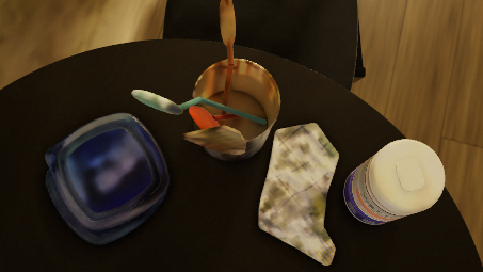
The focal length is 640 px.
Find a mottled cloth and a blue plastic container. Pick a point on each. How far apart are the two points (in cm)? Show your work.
Mottled cloth: at (295, 218), depth ~ 108.3 cm
Blue plastic container: at (119, 155), depth ~ 107.5 cm
Offset across the image ~ 31.2 cm
Depth offset = 108.3 - 107.5 = 0.8 cm
Total distance = sqrt(offset across the image**2 + depth offset**2) = sqrt(31.2**2 + 0.8**2) = 31.2 cm
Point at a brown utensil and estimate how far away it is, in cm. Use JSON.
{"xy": [226, 140], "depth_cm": 88.2}
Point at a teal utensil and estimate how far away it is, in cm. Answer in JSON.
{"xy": [149, 97], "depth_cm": 89.5}
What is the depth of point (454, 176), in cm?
193.8
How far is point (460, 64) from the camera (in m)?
2.037
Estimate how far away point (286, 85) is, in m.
1.163
